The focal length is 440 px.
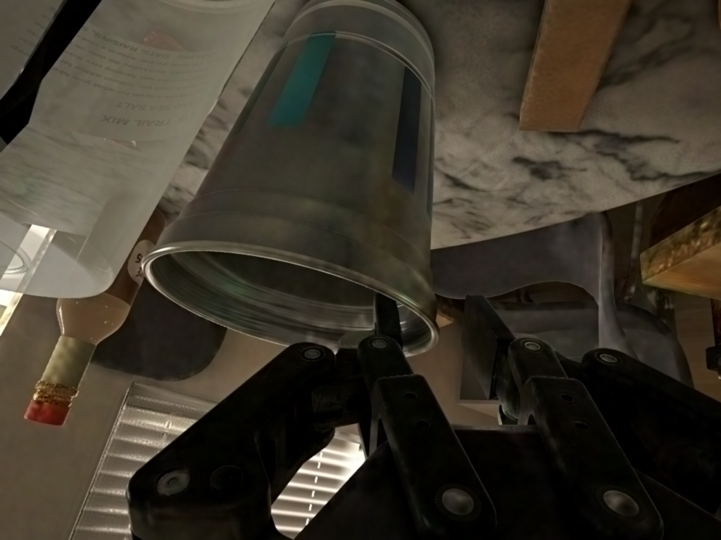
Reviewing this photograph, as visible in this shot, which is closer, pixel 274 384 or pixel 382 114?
pixel 274 384

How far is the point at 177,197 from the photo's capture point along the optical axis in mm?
345

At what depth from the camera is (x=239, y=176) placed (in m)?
0.120

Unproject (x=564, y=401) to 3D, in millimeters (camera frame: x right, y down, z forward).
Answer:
(43, 28, 92)

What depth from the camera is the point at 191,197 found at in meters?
0.341

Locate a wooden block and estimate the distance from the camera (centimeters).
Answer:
[553,73], 16.7 centimeters

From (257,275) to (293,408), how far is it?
3.00 inches

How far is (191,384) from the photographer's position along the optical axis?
1438 millimetres

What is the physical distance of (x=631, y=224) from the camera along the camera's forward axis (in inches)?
58.90

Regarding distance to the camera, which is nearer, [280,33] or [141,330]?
[280,33]

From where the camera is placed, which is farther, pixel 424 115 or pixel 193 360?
pixel 193 360

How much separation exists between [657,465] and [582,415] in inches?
1.43

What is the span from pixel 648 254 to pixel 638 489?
0.391 meters

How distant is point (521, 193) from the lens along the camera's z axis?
260mm

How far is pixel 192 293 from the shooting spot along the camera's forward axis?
0.538ft

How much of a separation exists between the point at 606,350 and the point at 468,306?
5.0 cm

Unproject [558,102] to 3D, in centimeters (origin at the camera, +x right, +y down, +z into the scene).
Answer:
(8.1, -6.9, 17.8)

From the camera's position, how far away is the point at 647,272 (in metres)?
0.390
